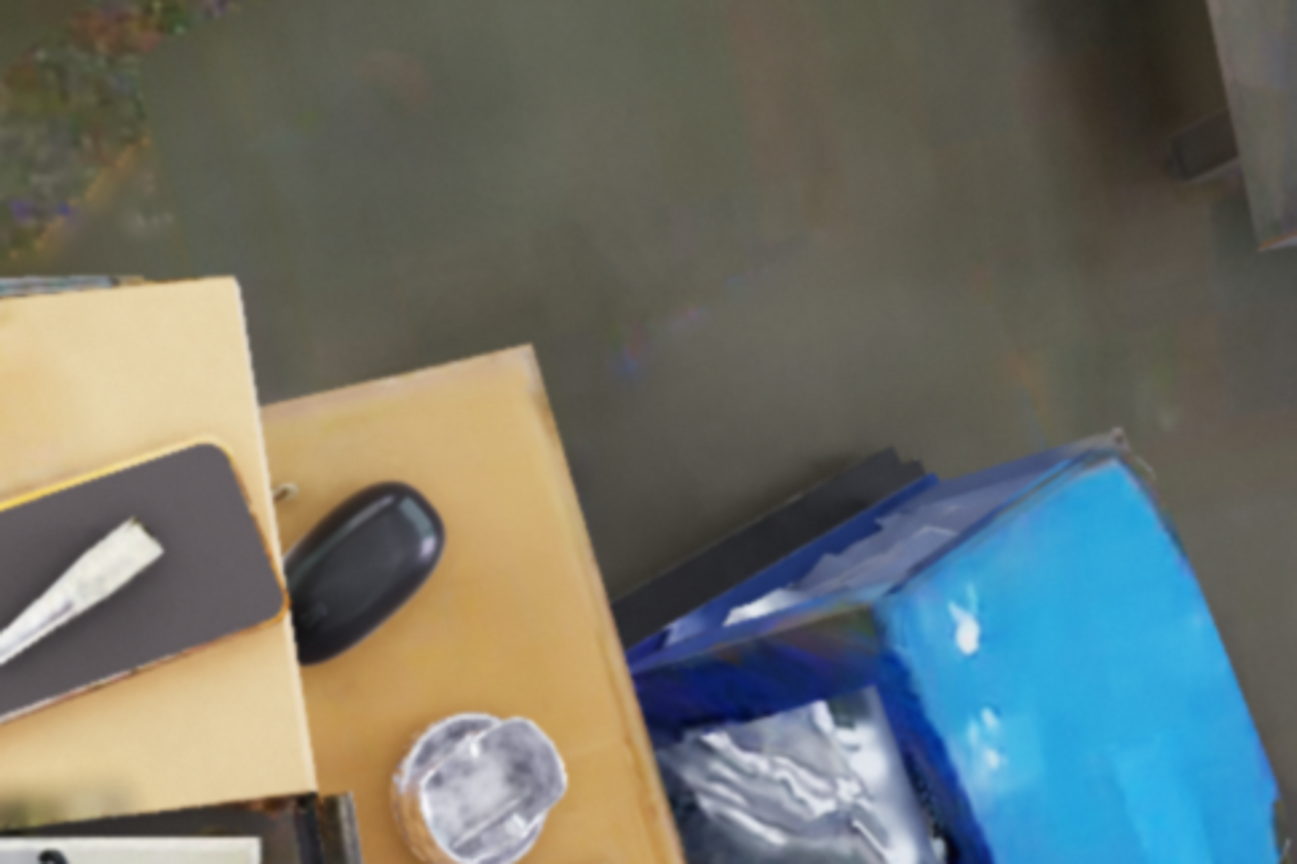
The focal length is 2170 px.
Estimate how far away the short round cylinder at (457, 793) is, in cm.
107.2
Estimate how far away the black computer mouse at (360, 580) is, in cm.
105.8
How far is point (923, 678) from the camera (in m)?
1.35
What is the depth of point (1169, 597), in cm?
143.5
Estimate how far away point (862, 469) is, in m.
1.88
